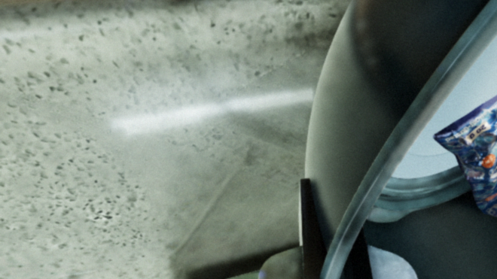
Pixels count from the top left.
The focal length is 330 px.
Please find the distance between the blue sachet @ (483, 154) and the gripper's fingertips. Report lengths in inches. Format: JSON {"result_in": 5.9}
